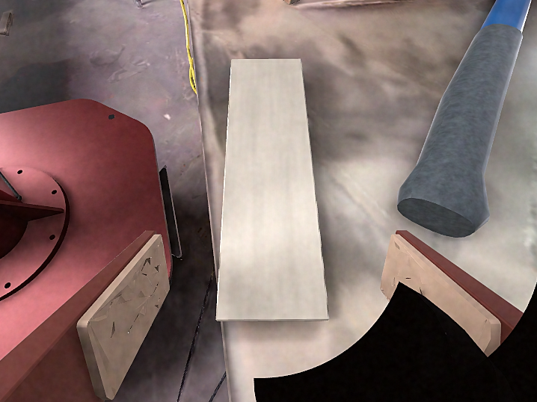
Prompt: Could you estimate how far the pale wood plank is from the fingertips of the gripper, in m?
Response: 0.038 meters.

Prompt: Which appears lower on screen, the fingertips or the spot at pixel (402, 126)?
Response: The fingertips.

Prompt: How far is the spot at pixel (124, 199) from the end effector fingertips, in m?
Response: 0.439 meters.

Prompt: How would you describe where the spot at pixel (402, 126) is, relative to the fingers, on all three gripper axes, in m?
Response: Right 0.082 meters, up 0.041 meters and forward 0.089 meters.

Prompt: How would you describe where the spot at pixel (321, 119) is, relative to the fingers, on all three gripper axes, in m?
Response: Right 0.033 meters, up 0.044 meters and forward 0.093 meters.

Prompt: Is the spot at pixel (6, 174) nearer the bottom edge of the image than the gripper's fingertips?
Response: No.

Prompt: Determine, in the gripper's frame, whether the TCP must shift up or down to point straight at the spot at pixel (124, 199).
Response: Down.

